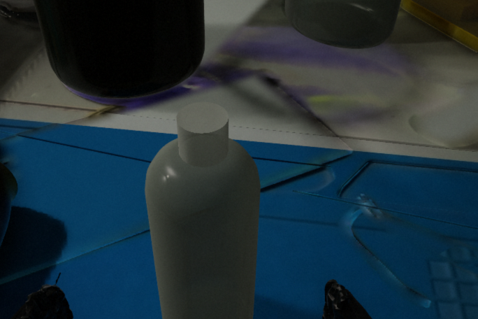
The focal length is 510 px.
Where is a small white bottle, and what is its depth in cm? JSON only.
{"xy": [209, 262], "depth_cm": 11.6}
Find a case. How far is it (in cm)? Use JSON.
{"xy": [465, 39], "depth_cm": 27.6}
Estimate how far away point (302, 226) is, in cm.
18.2
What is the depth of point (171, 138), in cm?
22.0
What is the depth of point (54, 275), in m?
0.168
